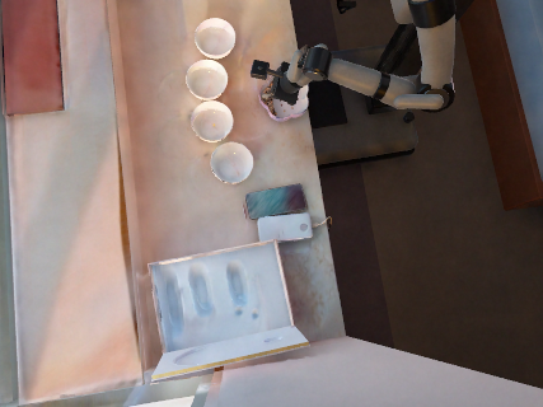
What is the depth value of the small white bowl at pixel column 202, row 124, in m? Just the number.
1.47
Along the viewing direction, how far away is the smartphone at pixel column 293, row 202, in m? Just the number.
1.43
Would you say the spot at column 429, row 251 sits under 0.9 m away from the camera?
no
Is the distance from the camera to the spot at column 538, row 267 greater than the distance to the white power bank at pixel column 281, row 232?
yes
Distance from camera to the dark red rectangular panel at pixel column 28, row 93: does it exceed 2 m?
no
Between the small white bowl at pixel column 202, row 124 and the smartphone at pixel column 293, row 202, what's the distance, in m? Just the number.
0.35
What's the range from the camera to the open box at pixel column 185, row 359, in m? Just the number.
1.13
